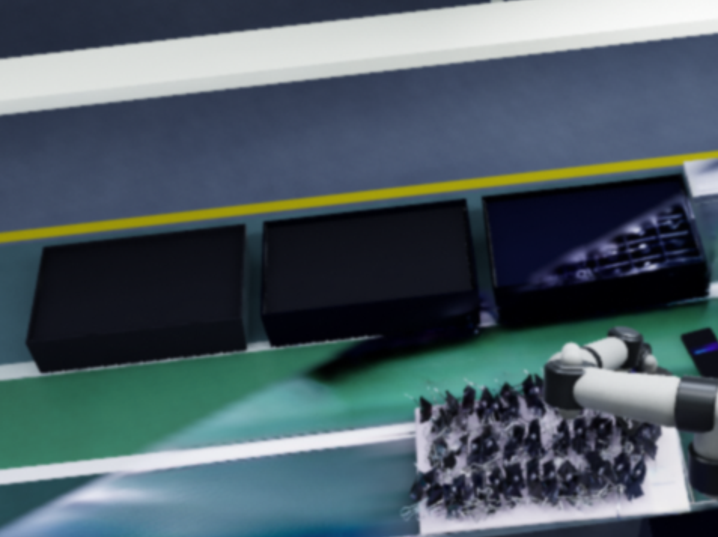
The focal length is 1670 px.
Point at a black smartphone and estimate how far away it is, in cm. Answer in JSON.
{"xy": [708, 367], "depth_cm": 338.2}
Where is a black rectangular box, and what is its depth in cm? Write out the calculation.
Pixel: (395, 285)
Edge pixels: (261, 285), (475, 260)
Apparent size = sqrt((475 - 261)^2 + (285 - 260)^2) = 215 px
Actual size: about 47.4 cm
Depth = focal length * actual size / apparent size = 1670 * 47.4 / 215 = 368.2 cm
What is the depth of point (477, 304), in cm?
349.5
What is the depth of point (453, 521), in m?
3.12
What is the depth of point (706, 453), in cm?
256.8
